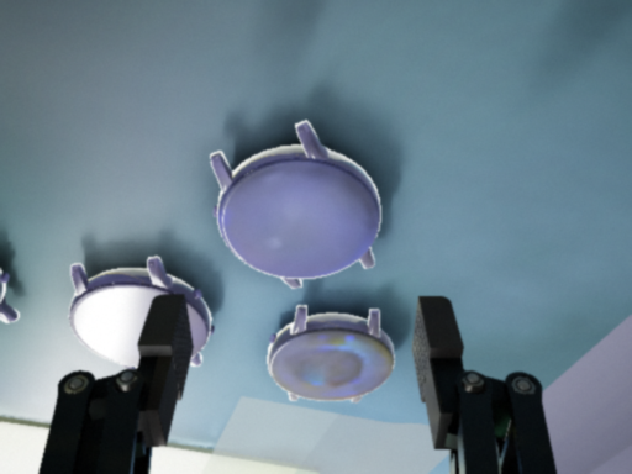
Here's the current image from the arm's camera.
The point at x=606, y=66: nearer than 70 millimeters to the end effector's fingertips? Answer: no
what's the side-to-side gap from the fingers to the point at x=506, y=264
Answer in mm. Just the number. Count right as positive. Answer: 69
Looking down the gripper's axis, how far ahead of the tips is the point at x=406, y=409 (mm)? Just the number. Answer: 70
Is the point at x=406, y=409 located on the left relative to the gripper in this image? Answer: no
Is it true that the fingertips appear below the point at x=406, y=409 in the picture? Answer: no
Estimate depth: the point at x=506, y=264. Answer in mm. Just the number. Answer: 206
